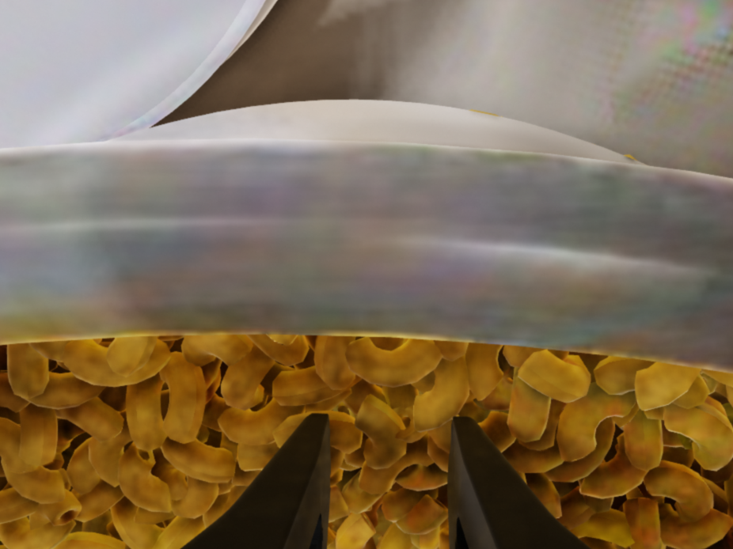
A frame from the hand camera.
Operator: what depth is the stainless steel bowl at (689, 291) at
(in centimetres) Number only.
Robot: 2.7
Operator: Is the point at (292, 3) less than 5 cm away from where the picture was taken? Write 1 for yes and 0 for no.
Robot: 0
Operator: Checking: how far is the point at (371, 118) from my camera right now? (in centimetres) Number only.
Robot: 7.3
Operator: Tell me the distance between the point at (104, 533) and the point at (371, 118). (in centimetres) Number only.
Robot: 11.1
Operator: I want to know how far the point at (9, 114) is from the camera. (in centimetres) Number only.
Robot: 10.9
